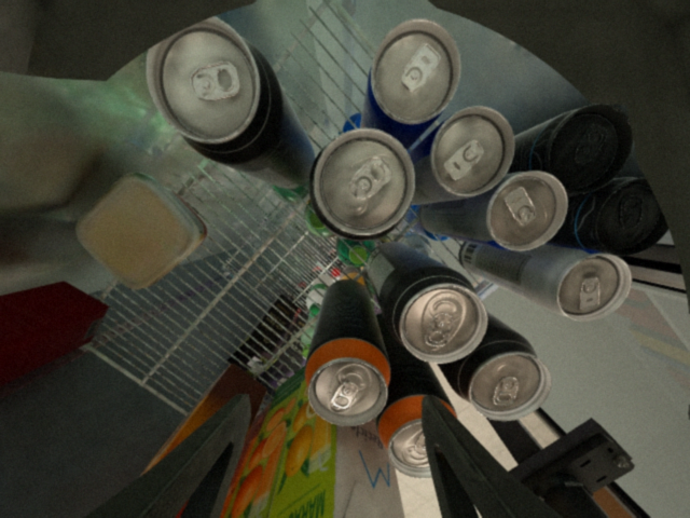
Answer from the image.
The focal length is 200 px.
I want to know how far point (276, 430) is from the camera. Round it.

23 centimetres

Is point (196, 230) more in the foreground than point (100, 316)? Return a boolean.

true

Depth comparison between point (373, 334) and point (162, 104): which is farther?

point (373, 334)

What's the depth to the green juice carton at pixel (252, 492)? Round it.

18 centimetres

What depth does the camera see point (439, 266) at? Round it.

14 centimetres

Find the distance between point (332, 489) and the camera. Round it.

13 centimetres

